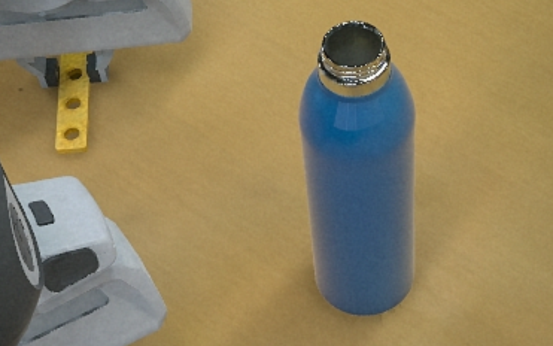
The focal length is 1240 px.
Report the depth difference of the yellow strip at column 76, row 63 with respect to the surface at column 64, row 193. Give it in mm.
304 millimeters

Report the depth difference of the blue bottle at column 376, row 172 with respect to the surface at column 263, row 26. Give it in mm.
-297 millimeters

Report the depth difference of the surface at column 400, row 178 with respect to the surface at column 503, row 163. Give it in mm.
-178 millimeters

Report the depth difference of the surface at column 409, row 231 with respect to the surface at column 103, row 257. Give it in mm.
122 millimeters

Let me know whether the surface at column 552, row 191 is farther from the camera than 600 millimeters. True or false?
true

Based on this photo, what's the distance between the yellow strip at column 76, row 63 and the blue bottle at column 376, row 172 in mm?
364 millimeters

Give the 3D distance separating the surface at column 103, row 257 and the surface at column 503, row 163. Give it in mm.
357 millimeters

